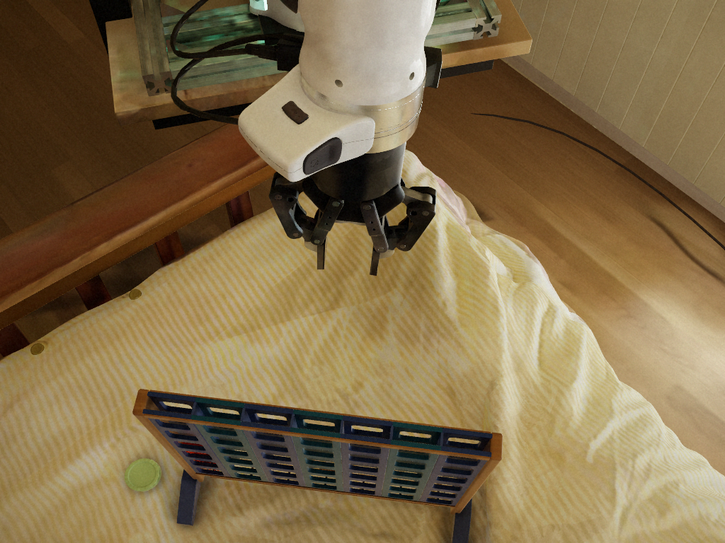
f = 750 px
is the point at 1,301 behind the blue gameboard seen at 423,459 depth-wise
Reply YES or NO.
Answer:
YES
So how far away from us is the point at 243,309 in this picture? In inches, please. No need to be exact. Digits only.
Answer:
32
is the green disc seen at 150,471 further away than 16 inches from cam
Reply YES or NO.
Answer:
YES
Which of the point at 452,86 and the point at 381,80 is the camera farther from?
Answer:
point at 452,86
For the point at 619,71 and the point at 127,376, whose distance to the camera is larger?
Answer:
point at 619,71
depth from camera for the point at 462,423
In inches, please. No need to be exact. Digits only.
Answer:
30
